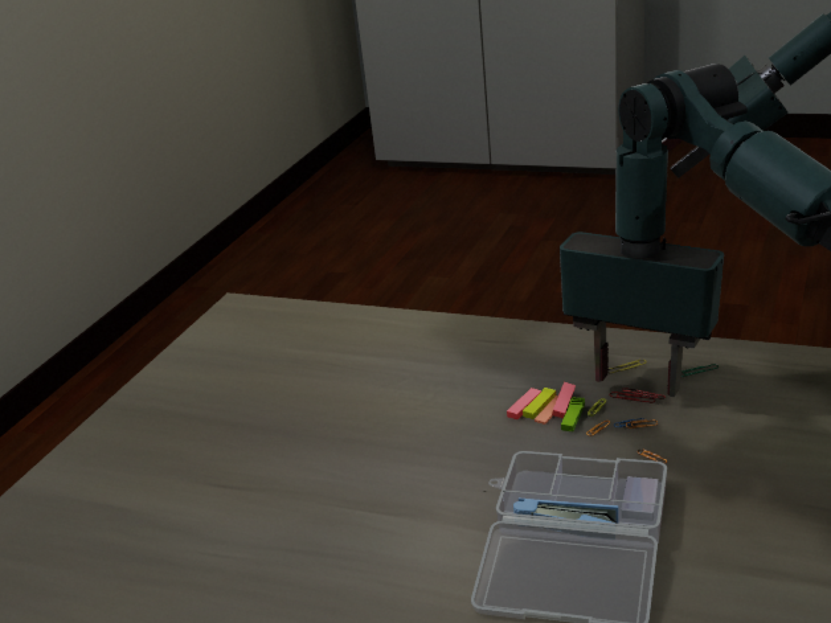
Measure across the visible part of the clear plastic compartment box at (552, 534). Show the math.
Physical size ≈ 14.4 cm
Edge pixels: (490, 527), (657, 548)
Size in the image = √((657 − 490)² + (548 − 527)²) = 168 px
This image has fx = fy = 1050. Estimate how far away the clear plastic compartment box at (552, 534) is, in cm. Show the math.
Depth = focal length × physical size ÷ size in the image = 1050 × 14.4 ÷ 168 = 90.0 cm
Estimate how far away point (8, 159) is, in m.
2.536
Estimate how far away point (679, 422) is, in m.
1.062
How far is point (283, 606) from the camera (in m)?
0.896
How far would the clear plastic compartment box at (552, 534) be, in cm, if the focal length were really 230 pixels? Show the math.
Depth = focal length × physical size ÷ size in the image = 230 × 14.4 ÷ 168 = 19.7 cm
